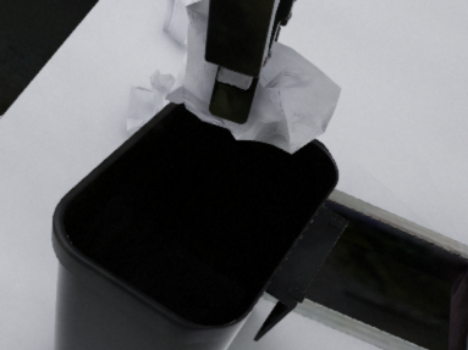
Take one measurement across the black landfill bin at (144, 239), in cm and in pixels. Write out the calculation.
Real span: about 14.4 cm
Edge pixels: (99, 163), (263, 336)
Apparent span = sqrt((263 - 99)^2 + (336 - 163)^2) = 238 px
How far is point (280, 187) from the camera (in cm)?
52.8
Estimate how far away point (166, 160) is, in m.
0.519
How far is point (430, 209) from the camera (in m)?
0.741
